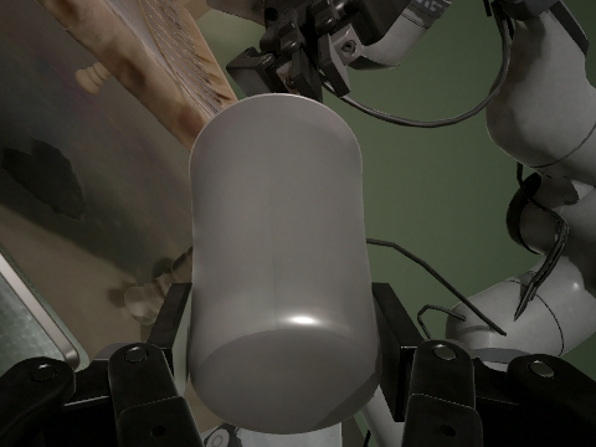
- Is the grey cylinder at pixel (266, 333) farther from the camera than point (575, 106)?
- no
- What depth does the camera see point (388, 60) at? Tell me briefly.
- Around 19.0in.
- Measure the straight-line distance from point (538, 71) to the grey cylinder at pixel (266, 333). Answer in a sentence.
- It comes to 19.9in.
- How far back from the lens is point (258, 323)? Tell me briefly.
- 4.4in from the camera.
- If I'm looking through this camera, how far away is point (312, 373)? Tell me briefly.
- Close to 4.7in.
